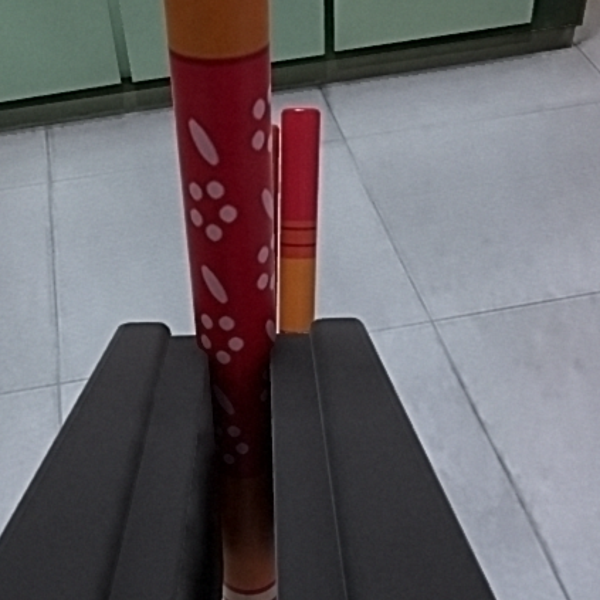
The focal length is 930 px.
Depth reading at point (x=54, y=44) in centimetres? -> I'd say 157cm.
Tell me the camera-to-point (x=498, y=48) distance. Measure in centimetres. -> About 178cm from the camera.
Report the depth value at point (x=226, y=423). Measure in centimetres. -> Around 7cm.
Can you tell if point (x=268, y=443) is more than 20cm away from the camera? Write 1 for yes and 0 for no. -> 0
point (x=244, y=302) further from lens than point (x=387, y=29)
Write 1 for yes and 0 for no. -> 0
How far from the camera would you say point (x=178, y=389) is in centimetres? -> 6cm from the camera.
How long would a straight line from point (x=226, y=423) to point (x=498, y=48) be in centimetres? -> Estimated: 180cm.
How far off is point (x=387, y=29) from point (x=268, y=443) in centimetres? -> The distance is about 169cm.
